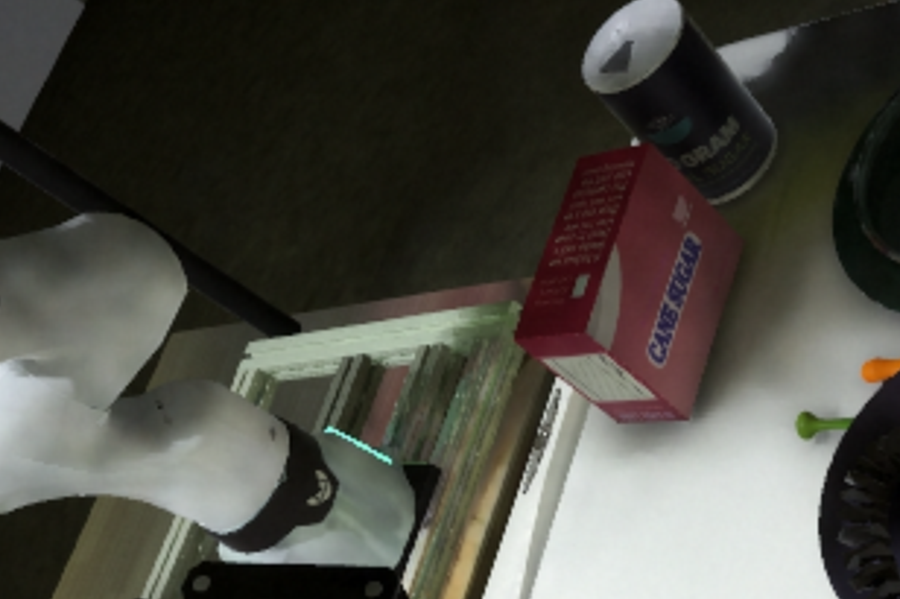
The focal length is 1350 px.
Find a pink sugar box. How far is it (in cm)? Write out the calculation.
Position in the image: (626, 258)
Opposite edges: (593, 403), (671, 166)
Span in pixels = √((671 − 593)² + (403 − 166)²) = 250 px
Physical span ≈ 17.2 cm
Depth = focal length × physical span ÷ span in pixels = 1350 × 17.2 ÷ 250 = 92.9 cm
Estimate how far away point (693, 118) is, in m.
0.953
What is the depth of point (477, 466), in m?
1.250
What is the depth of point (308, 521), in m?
1.136
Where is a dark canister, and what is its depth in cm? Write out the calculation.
Position in the image: (685, 74)
Opposite edges: (610, 18), (755, 180)
Span in pixels = √((755 − 610)² + (180 − 18)²) = 217 px
Physical span ≈ 15.7 cm
Depth = focal length × physical span ÷ span in pixels = 1350 × 15.7 ÷ 217 = 97.7 cm
